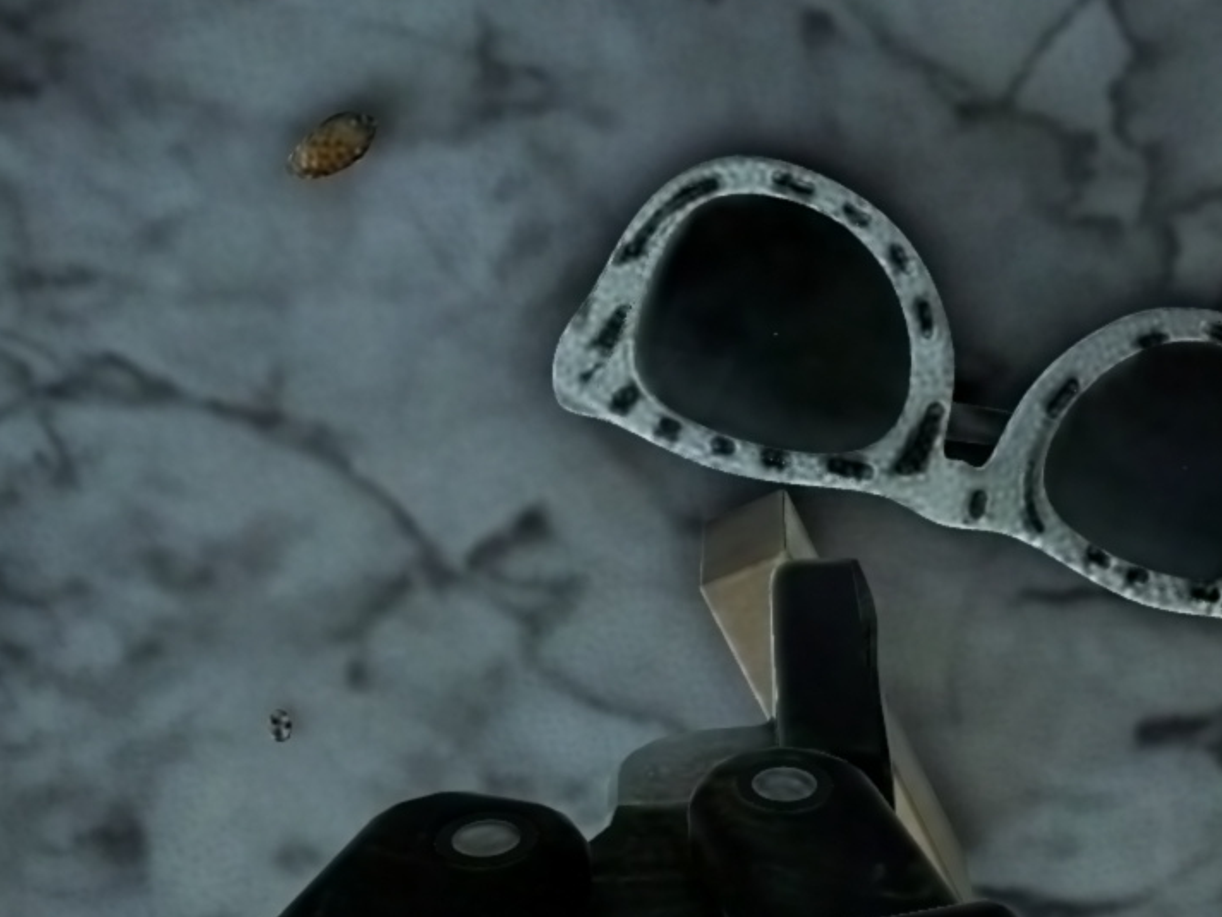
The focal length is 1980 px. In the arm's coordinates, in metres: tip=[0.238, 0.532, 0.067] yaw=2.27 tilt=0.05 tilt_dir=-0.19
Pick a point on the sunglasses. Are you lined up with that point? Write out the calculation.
Sunglasses: at (1131, 528)
Spot straight below the gripper: (934, 237)
Error right in the picture ≈ 0.028 m
Error up in the picture ≈ -0.039 m
Picture right, in the arm's axes = (cos(yaw), sin(yaw)) = (cos(2.27), sin(2.27)) = (-0.644, 0.765)
Picture up, in the arm's axes = (-sin(yaw), cos(yaw)) = (-0.765, -0.644)
Move = error right × picture right + error up × picture up = 0.028 × (-0.644, 0.765) + (-0.039) × (-0.765, -0.644) = (0.012, 0.047) m
New position = tip + move = (0.238, 0.532) + (0.012, 0.047) = (0.250, 0.579) m
Length of the move = √(0.012² + 0.047²) = 0.049 m
Lined up (within 0.02 m)? 0.049 ≥ 0.02, so no
